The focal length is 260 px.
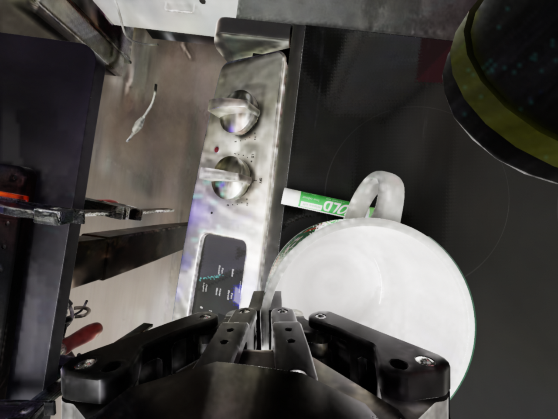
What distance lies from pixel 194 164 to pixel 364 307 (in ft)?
3.773

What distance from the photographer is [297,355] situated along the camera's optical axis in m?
0.081

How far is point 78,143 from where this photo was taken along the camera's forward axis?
11.50 inches

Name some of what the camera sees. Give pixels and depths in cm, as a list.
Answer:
- stove knob [238,110]: 28.3 cm
- green white marker [307,201]: 27.1 cm

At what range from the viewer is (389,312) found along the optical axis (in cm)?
21.3

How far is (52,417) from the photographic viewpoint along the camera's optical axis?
1210mm

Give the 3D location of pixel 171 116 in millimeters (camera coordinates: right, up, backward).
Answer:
(-516, 447, -1232)

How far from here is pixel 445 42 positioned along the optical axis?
0.956 ft

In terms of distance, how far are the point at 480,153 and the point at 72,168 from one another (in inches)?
18.18

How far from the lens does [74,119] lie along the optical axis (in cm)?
29.2

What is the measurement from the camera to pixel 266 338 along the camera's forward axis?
0.459 feet

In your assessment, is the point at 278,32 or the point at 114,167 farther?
the point at 114,167

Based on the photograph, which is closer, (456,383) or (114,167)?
(456,383)

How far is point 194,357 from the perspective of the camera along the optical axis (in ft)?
0.393

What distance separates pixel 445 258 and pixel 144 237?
61.2 cm

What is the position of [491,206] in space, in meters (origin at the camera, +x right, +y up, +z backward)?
(0.237, 0.004, -0.287)

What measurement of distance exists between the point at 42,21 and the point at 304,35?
1.066 meters

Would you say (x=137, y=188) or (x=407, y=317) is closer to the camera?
(x=407, y=317)
